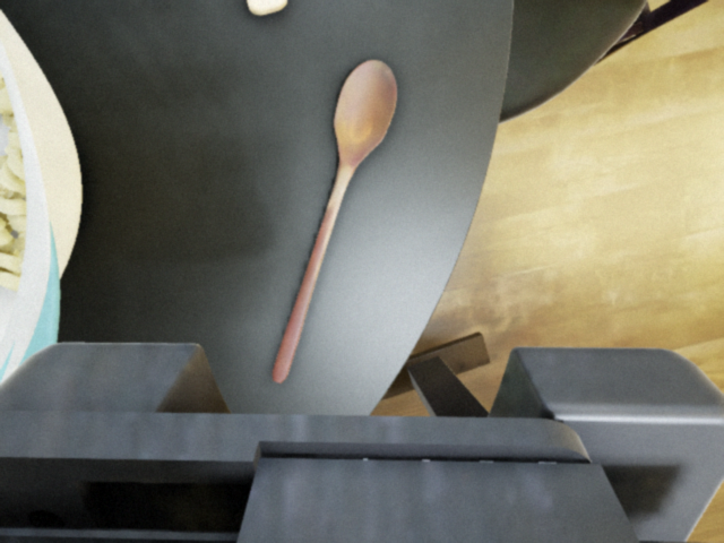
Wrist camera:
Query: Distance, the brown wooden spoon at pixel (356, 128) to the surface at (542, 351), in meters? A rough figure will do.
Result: about 0.29m
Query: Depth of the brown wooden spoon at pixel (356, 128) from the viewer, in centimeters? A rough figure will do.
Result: about 31cm
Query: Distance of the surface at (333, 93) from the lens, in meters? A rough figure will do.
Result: about 0.31m
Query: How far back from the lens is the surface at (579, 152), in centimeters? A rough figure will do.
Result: about 112cm
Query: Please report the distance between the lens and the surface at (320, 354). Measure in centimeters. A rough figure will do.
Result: about 34cm
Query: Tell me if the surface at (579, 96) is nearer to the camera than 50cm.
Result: no
